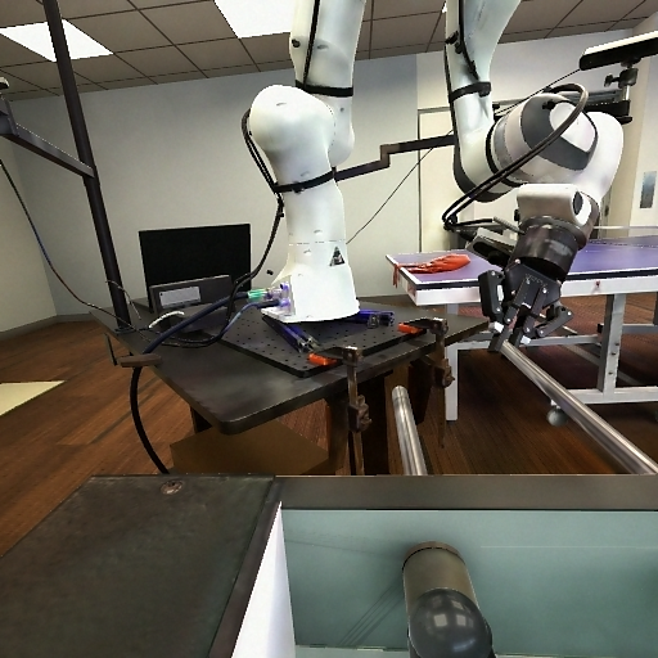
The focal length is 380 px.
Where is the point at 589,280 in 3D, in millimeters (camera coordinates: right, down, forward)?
(932, -173, 1359)

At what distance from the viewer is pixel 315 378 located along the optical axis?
56.7 centimetres

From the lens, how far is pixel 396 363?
62.9cm

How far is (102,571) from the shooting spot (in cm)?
15.7

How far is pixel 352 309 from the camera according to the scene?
72.6 cm

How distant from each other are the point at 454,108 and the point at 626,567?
609 mm

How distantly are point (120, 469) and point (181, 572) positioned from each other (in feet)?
6.179

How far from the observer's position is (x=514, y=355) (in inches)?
17.77

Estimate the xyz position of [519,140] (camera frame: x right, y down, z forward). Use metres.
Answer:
(0.240, -0.237, 0.478)

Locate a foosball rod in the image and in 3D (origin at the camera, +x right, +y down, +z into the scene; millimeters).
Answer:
(442, 591), at (42, 98, 141)

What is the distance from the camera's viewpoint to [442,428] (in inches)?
28.21

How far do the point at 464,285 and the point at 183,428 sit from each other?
5.261 feet

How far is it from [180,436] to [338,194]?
171.2 centimetres

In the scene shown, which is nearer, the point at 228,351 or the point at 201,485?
the point at 201,485

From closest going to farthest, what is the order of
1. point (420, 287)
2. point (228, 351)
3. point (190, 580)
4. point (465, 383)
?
point (190, 580) → point (228, 351) → point (420, 287) → point (465, 383)

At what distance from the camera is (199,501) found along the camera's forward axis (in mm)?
194

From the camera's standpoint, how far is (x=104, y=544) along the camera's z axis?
0.561 ft

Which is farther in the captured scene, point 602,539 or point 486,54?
point 486,54
